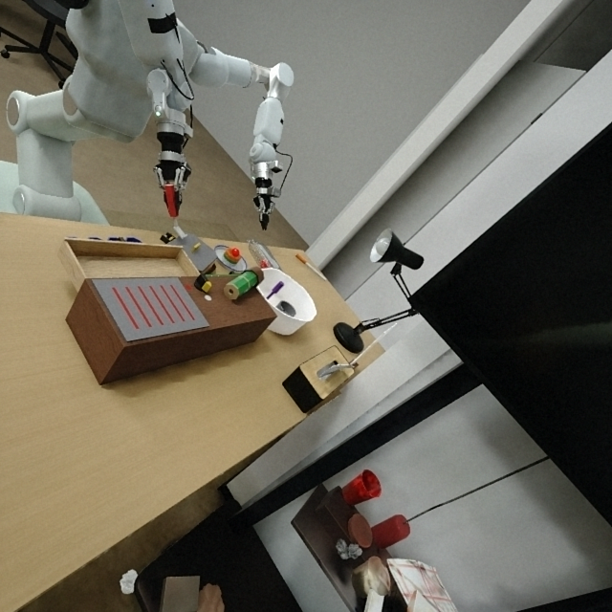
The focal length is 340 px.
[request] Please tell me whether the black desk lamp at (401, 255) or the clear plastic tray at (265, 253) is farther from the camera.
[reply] The clear plastic tray.
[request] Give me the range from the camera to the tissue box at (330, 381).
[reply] 36.0 inches.
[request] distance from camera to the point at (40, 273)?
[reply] 26.0 inches.
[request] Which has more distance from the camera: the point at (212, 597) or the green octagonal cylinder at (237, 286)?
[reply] The point at (212, 597).
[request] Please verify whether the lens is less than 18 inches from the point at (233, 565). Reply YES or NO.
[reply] NO.
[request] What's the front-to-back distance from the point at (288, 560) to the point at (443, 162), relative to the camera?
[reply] 25.6 inches.
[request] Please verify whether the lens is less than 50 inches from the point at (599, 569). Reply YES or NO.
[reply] YES.
